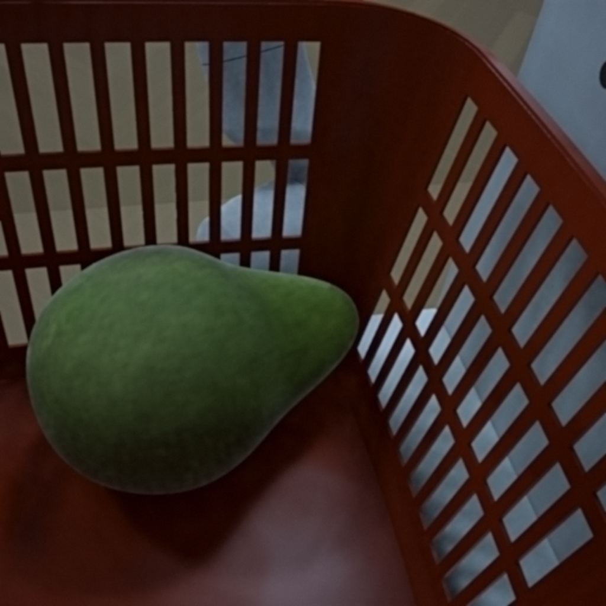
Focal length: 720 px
**The red plastic basket seen at (291, 542): less than 38 centimeters from camera? True or false?**
True.

**closest to cam between the point at (217, 367) and the point at (303, 479)?**
The point at (217, 367).

**What distance is the point at (141, 39) from the camera at?**
17.2 centimeters.

**distance camera the point at (554, 511)**
14.2 centimeters.

**So how far is the green pear seen at (182, 330) from the red plastic basket seen at (291, 542)?**
7.2 centimeters.

**When you look at this photo, can you tell me which of the two, the point at (357, 463) or the green pear seen at (182, 330), is positioned farther away from the camera that took it?**
The point at (357, 463).

